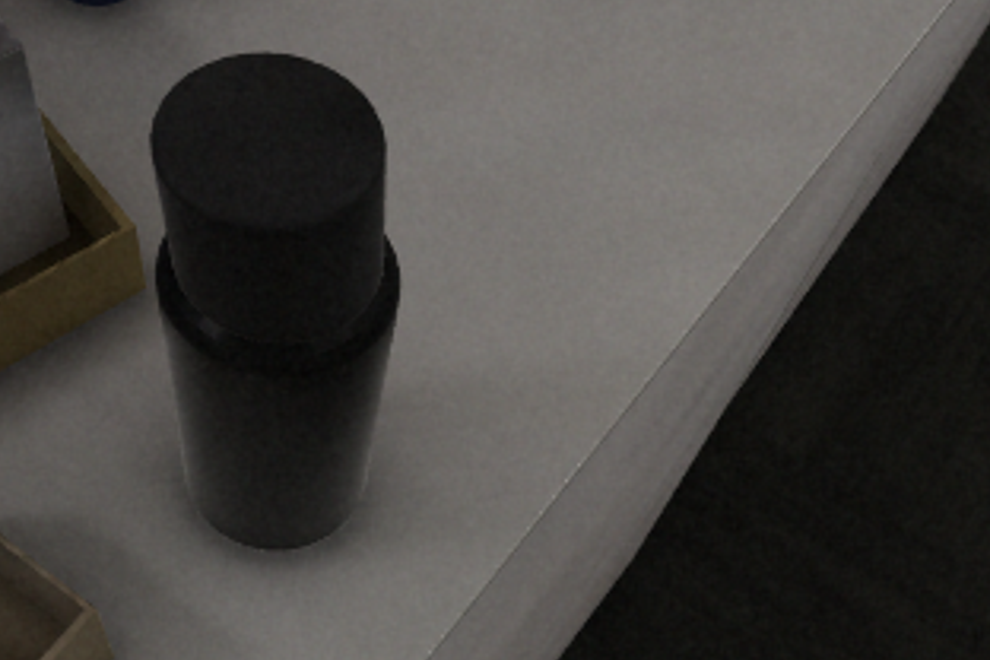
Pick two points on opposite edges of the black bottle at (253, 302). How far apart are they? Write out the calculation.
True span ≈ 7.6 cm
Opposite edges: (159, 306), (399, 296)
Span in pixels = √((399 - 159)² + (306 - 296)²) = 240 px
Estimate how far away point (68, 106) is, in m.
0.652
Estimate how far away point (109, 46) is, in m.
0.672
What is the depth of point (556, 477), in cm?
56.5
